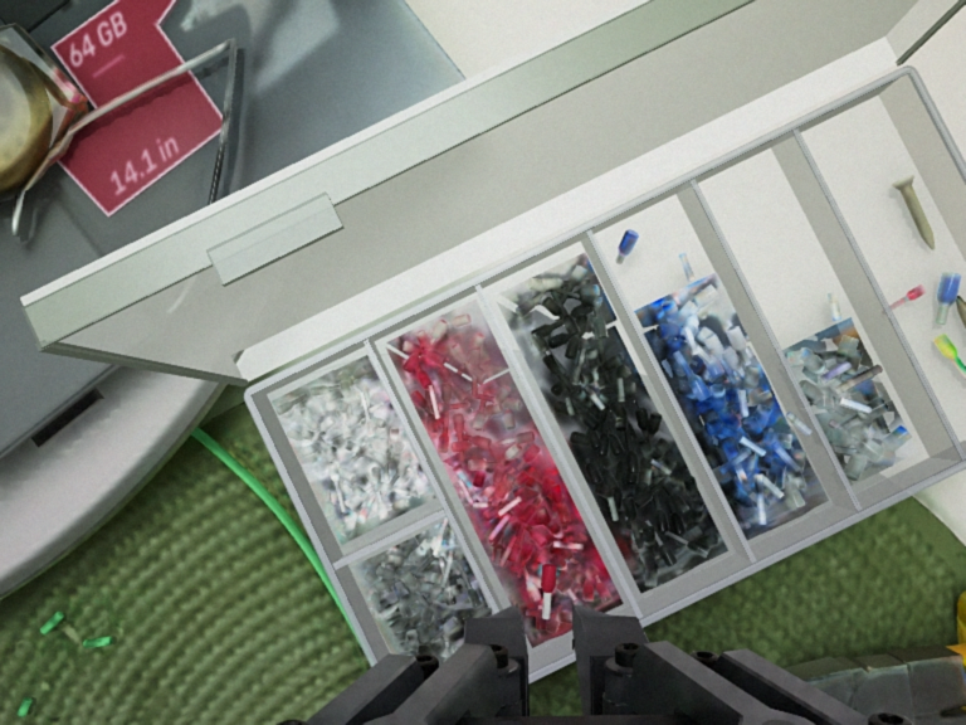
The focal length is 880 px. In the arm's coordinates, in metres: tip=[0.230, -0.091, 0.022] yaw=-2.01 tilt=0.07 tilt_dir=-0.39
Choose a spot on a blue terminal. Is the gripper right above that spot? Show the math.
Blue terminal: pixel (951, 293)
Where the gripper would land: (537, 586)
Offset right in the picture ≈ 0.127 m
Offset up in the picture ≈ 0.085 m
Picture right, in the arm's axes = (cos(yaw), sin(yaw)) = (cos(-2.01), sin(-2.01)) = (-0.425, -0.905)
Picture up, in the arm's axes = (-sin(yaw), cos(yaw)) = (0.905, -0.425)
Move = offset right · picture right + offset up · picture up = 0.127 · (-0.425, -0.905) + 0.085 · (0.905, -0.425) = (0.023, -0.151) m
New position = tip + move = (0.230, -0.091) + (0.023, -0.151) = (0.253, -0.242) m
Distance to move = √(0.023² + (-0.151)²) = 0.153 m
Lined up (within 0.02 m)? 0.153 ≥ 0.02, so no
